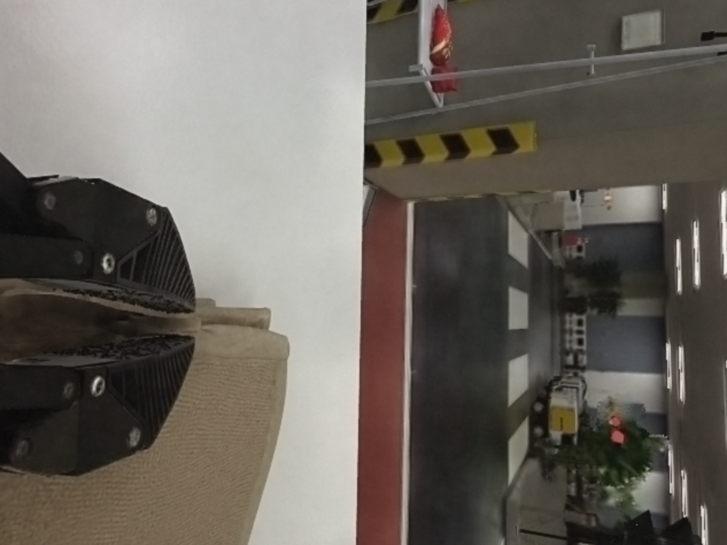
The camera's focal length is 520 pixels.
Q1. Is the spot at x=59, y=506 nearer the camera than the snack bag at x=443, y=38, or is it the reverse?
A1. the spot at x=59, y=506

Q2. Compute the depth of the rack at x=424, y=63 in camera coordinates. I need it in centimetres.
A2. 181.4 centimetres

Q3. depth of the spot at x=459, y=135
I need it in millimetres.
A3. 2036 millimetres

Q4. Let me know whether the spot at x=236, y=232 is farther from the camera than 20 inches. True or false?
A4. false

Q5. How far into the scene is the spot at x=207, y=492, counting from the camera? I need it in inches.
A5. 9.9 inches

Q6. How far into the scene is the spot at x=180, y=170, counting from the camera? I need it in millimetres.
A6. 297 millimetres

